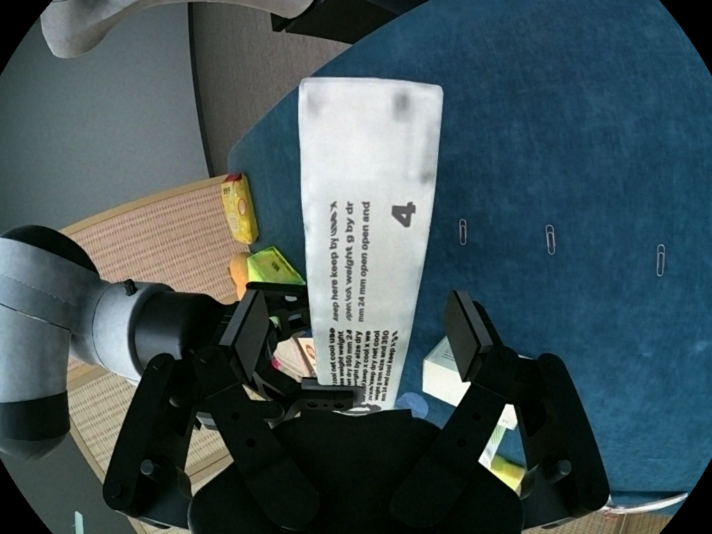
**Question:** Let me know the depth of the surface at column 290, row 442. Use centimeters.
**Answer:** 6.0 centimeters, roughly.

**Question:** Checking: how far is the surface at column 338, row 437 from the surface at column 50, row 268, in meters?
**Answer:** Around 0.218 meters, point to point.

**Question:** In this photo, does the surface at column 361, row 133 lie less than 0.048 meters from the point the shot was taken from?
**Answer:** no

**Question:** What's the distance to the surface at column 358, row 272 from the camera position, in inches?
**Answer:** Estimated at 4.5 inches.

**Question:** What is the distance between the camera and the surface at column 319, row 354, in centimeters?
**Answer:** I'd say 14.0 centimeters.

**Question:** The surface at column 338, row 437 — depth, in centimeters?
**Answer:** Around 6.2 centimeters.

